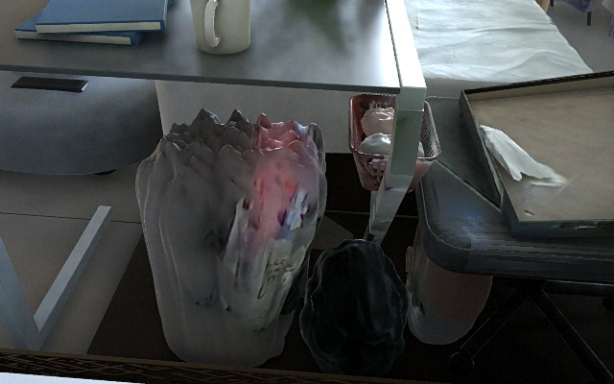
Comparing the translucent grey sack at (220,217) and the crumpled tissue at (493,136), the more distant object is the crumpled tissue.
Looking at the black bag at (365,326) and the blue book at (106,38), what sits nearer the lens is the blue book.
Of the spot at (425,259) and the spot at (188,235), the one sitting further away is the spot at (425,259).
Seen from the camera, the spot at (151,282) lies at a depth of 1.179 m.
The image puts the spot at (305,64) at a depth of 0.659 m.
The image puts the spot at (547,127) at a depth of 0.967 m.
